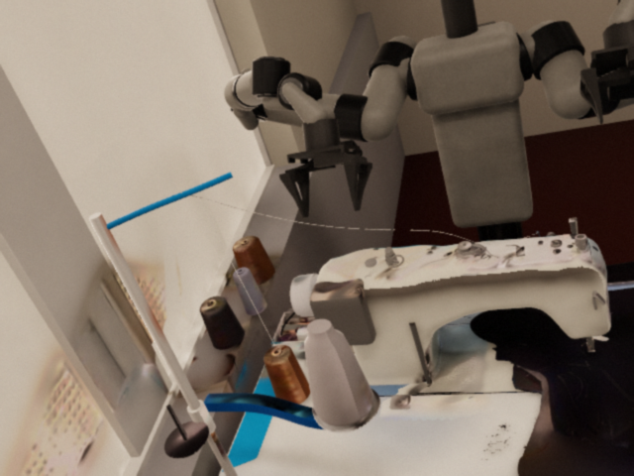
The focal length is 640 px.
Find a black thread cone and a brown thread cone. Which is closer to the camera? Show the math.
Black thread cone: pixel (222, 325), depth ≈ 135.3 cm
Brown thread cone: pixel (246, 248), depth ≈ 151.5 cm
Compare the depths: 135.3 < 151.5
Closer to the camera: black thread cone
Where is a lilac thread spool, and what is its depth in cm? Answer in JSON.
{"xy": [250, 288], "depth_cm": 142.0}
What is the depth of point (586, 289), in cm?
97.0
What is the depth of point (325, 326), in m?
0.79
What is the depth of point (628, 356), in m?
1.05
